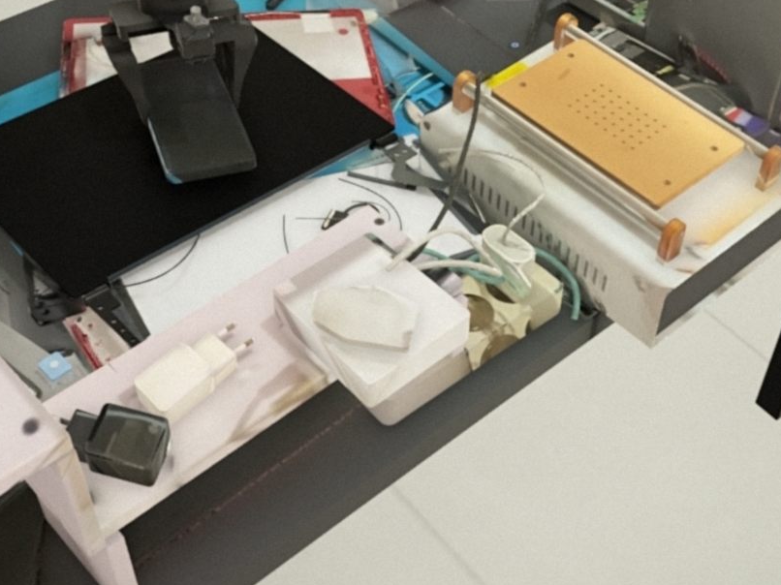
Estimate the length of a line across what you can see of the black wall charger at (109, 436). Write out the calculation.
True size ≈ 4.5 cm
Opposite edges: (99, 473), (118, 404)
Apparent size = √((118 − 99)² + (473 − 404)²) = 72 px
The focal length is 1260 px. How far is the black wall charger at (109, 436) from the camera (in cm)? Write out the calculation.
Distance = focal length × true size ÷ apparent size = 1260 × 4.5 ÷ 72 = 78.8 cm
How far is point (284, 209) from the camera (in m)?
1.083
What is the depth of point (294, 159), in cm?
110.9
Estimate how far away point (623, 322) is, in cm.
101.9
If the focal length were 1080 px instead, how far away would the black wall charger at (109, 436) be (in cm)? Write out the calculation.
Distance = focal length × true size ÷ apparent size = 1080 × 4.5 ÷ 72 = 67.5 cm
